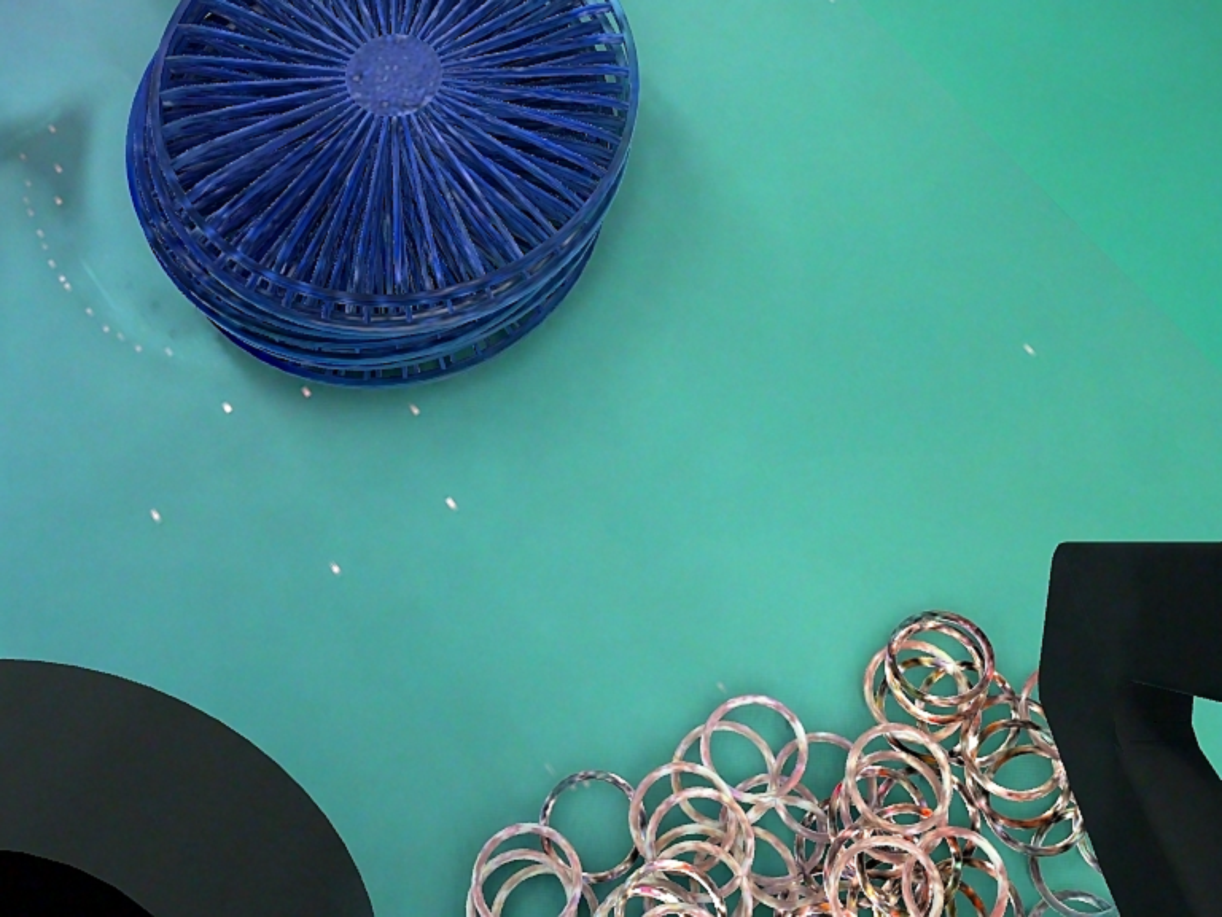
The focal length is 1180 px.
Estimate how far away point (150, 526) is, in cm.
36.0
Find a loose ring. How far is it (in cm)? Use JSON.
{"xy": [853, 753], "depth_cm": 32.8}
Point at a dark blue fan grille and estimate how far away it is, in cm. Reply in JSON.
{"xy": [396, 83], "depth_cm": 35.0}
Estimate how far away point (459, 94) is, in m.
0.350
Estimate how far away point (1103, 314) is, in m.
0.383
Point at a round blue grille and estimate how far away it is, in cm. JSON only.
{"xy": [328, 374], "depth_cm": 36.7}
